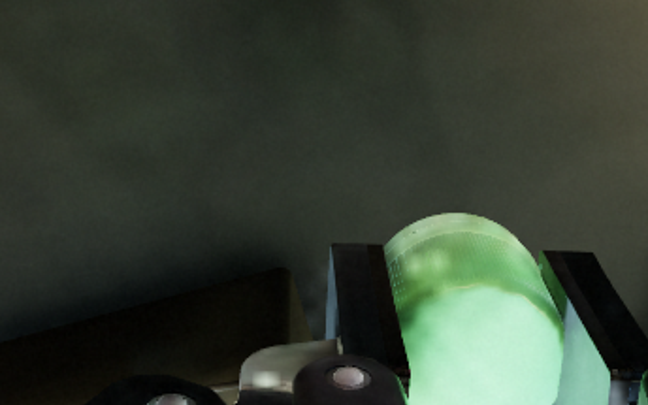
Prompt: Estimate the camera's range to the point at x=319, y=223.
Response: Approximately 275 mm

Prompt: Which is nearer to us in this shot, the point at x=74, y=166 or the point at x=334, y=377?
Response: The point at x=334, y=377

Prompt: Say the depth of the point at x=23, y=36.
Response: Approximately 256 mm

Prompt: How far back from the lens is the point at x=547, y=59?
Response: Approximately 265 mm

Prompt: Looking at this photo, what's the depth of the point at x=119, y=104?
Response: Approximately 262 mm

Prompt: What is the depth value of the point at x=16, y=136?
Response: Approximately 264 mm

Prompt: How far would I have to move to get from the point at x=319, y=223 to the point at x=23, y=36 in a straight line?
Response: Approximately 79 mm

